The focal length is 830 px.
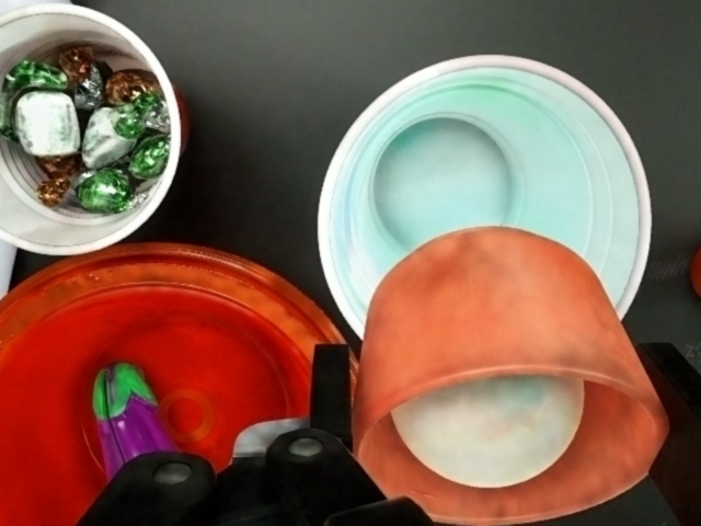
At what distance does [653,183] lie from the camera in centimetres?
36.2

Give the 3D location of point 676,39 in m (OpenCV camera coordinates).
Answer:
(0.138, -0.094, 0.350)

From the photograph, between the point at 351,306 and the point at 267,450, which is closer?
the point at 267,450

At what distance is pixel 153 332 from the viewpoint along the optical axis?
374 mm

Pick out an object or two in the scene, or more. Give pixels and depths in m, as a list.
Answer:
- green wrapped sweet (125,121): 0.283 m

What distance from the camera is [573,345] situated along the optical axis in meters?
0.136

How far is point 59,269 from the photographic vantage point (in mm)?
321

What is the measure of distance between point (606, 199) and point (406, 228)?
4.51 inches

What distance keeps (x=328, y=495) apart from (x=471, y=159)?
10.48 inches

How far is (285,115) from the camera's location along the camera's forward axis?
14.06 inches

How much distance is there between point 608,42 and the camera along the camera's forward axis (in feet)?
1.150

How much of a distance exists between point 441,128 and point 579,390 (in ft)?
0.698

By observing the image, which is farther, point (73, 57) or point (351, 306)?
point (73, 57)

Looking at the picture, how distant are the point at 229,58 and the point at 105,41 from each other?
7.5cm

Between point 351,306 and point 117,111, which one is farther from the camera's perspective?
point 117,111

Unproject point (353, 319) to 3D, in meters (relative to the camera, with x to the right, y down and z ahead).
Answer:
(0.001, 0.017, 0.247)

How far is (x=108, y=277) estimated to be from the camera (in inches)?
12.49

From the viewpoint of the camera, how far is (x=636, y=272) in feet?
0.803
